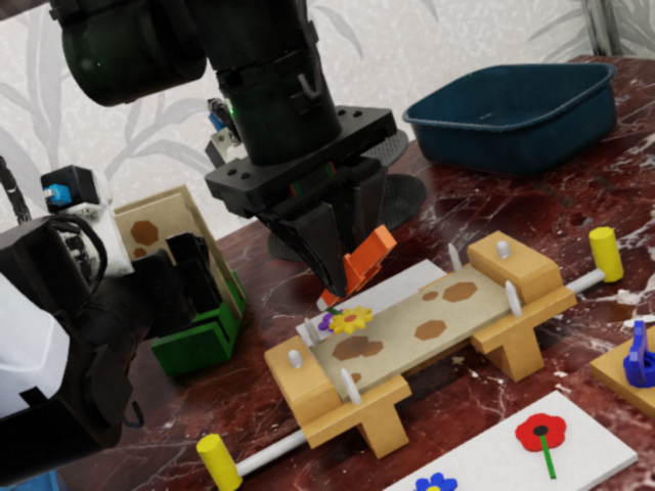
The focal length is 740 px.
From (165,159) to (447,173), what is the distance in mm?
365

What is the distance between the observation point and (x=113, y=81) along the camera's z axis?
409mm

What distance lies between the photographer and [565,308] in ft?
1.655

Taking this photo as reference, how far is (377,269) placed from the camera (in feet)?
1.448

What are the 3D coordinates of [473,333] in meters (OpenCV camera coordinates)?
(0.098, 0.060, 0.502)

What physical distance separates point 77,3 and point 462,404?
34.9cm

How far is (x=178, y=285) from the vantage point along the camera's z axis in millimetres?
579

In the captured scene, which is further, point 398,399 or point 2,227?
point 2,227

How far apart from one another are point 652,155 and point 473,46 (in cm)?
41.6

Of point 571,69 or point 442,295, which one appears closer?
point 442,295

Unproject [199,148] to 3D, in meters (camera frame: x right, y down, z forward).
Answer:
(-0.169, -0.127, 0.980)

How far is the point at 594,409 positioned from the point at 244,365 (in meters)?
0.315

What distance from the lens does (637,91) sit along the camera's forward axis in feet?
2.914

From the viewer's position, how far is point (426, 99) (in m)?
0.944

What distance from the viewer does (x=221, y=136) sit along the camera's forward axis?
494 millimetres

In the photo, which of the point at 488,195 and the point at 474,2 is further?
the point at 474,2

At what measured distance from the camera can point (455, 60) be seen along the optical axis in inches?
42.29
